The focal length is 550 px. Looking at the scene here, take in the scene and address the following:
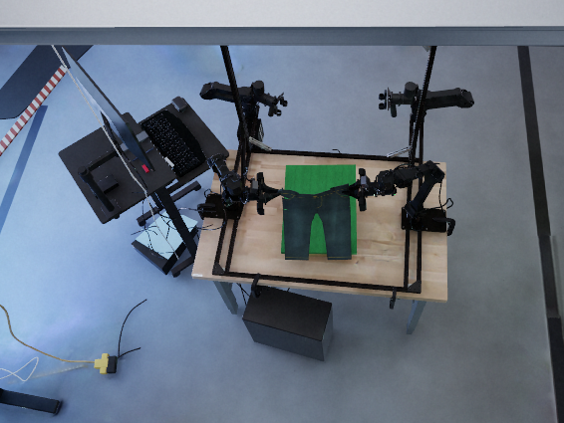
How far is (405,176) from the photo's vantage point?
225.5 cm

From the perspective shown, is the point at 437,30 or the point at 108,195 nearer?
the point at 437,30

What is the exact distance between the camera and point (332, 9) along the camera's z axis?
0.84 meters

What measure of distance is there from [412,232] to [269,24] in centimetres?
206.5

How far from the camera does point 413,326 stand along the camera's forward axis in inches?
125.93

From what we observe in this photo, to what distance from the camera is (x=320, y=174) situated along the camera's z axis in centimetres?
283.9

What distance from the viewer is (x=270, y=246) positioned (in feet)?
9.11

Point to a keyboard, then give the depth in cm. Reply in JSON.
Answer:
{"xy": [167, 142], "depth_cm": 305.1}

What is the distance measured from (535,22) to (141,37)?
1.913 ft

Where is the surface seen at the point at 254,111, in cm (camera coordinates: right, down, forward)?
(-15.3, -55.6, 310.3)

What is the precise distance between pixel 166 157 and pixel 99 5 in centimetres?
213.4

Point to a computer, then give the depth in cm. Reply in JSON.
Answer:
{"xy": [301, 328], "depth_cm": 294.4}

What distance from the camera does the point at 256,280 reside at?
104.20 inches

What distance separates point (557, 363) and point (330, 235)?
168.3cm

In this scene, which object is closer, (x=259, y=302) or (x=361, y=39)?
(x=361, y=39)

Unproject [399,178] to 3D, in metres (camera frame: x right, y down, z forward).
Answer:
(0.470, -0.132, 2.234)

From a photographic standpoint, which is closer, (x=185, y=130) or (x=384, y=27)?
(x=384, y=27)

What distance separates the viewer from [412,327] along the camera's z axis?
3218 mm

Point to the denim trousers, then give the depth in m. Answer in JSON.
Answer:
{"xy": [293, 220], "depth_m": 2.491}

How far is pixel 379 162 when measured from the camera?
116.25 inches
